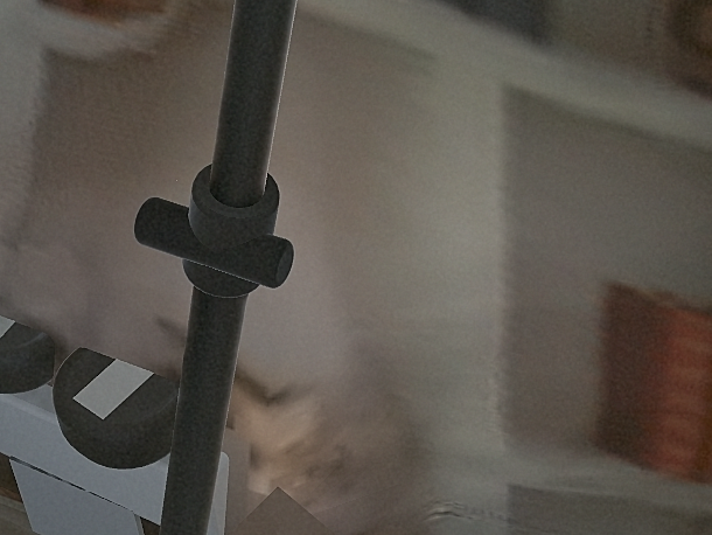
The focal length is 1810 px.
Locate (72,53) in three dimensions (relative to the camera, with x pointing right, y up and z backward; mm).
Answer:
(-95, 72, -606)

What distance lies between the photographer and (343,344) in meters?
0.657

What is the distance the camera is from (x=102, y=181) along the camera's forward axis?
0.645 m

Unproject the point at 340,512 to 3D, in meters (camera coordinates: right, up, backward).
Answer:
(-0.006, -0.095, -0.704)

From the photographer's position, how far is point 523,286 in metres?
0.606

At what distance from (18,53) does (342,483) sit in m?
0.207

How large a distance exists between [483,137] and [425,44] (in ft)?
0.120

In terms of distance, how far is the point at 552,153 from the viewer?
55.3 centimetres

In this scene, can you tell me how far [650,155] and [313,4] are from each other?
11.2 centimetres

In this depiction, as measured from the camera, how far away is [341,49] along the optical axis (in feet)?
1.839

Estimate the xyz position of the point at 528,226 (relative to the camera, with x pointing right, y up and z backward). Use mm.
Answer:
(56, 13, -583)

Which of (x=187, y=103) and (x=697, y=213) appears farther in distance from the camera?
(x=187, y=103)

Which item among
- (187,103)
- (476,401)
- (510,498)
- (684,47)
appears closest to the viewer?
(684,47)

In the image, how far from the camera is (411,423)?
2.244 feet

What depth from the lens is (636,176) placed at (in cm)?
54.7

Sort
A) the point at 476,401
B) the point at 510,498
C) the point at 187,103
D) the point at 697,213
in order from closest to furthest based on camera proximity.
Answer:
1. the point at 697,213
2. the point at 187,103
3. the point at 476,401
4. the point at 510,498

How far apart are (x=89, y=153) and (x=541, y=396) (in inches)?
7.20

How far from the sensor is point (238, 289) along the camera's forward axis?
498 mm

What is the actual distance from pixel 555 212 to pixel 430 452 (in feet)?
0.505

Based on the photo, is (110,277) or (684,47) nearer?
(684,47)

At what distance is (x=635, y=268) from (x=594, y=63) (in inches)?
3.55

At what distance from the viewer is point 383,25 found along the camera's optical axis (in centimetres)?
54.6

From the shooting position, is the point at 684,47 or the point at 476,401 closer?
the point at 684,47
